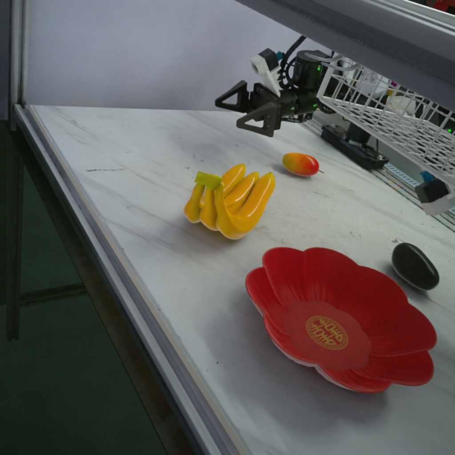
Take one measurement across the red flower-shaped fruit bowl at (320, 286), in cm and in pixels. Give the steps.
True span ≈ 24.5 cm
Opposite edges: (254, 269), (434, 371)
Span in pixels = √((434 - 254)² + (371 - 269)²) = 207 px
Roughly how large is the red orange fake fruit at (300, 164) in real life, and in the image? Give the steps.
True span ≈ 8.2 cm
Opposite edges: (281, 160), (319, 168)
Span in pixels = √((319 - 281)² + (168 - 160)²) = 39 px
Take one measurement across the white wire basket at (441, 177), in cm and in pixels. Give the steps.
True span ≈ 3.1 cm
Opposite edges: (371, 134), (400, 89)
Span in pixels = √((400 - 371)² + (134 - 89)²) = 54 px
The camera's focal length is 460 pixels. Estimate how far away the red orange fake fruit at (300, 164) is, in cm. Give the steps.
Distance from the camera = focal length · true span / span in pixels = 460 · 8.2 / 39 = 96.7 cm
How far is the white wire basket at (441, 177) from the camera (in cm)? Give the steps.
Distance from the camera = focal length · true span / span in pixels = 460 · 3.1 / 54 = 26.4 cm
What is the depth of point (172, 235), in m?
0.708
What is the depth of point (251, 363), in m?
0.541
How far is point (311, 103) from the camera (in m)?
0.977
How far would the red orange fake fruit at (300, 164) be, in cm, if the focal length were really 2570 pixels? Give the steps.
Distance from the camera = focal length · true span / span in pixels = 2570 · 8.2 / 39 = 540.4 cm
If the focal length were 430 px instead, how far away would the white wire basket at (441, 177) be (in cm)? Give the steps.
Distance from the camera = focal length · true span / span in pixels = 430 · 3.1 / 54 = 24.7 cm
